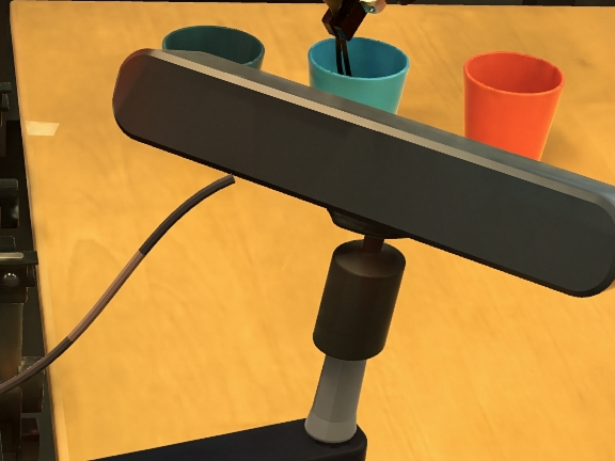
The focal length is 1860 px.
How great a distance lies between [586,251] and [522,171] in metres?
0.03

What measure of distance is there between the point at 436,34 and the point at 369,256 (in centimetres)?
113.8

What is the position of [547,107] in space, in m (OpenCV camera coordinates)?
(0.181, -0.093, 1.401)

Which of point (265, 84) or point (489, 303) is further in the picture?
point (489, 303)

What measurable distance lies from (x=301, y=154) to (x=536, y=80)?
0.92 meters

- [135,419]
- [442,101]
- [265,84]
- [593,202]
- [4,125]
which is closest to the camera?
[593,202]

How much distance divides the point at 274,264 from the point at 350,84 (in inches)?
6.51

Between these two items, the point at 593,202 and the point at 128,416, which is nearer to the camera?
the point at 593,202

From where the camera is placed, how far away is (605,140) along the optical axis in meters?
1.52

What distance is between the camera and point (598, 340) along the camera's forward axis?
125.3 centimetres

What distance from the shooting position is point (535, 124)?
1.41 meters

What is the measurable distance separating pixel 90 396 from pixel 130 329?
0.08 metres

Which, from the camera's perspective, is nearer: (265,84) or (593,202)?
(593,202)

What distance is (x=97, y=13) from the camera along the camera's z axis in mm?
1659

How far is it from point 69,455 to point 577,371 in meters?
0.34

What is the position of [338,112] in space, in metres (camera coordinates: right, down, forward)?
(0.009, -0.035, 0.550)

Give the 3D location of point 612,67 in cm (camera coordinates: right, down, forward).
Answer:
(27.1, -14.5, 165.2)

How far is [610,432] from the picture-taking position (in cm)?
115.9

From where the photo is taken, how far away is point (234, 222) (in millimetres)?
1351

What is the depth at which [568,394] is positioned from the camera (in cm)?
119.3

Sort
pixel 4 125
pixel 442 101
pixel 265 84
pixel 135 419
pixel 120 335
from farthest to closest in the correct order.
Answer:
pixel 4 125, pixel 442 101, pixel 120 335, pixel 135 419, pixel 265 84

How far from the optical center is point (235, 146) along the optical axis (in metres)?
0.57

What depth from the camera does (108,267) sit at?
1281 millimetres
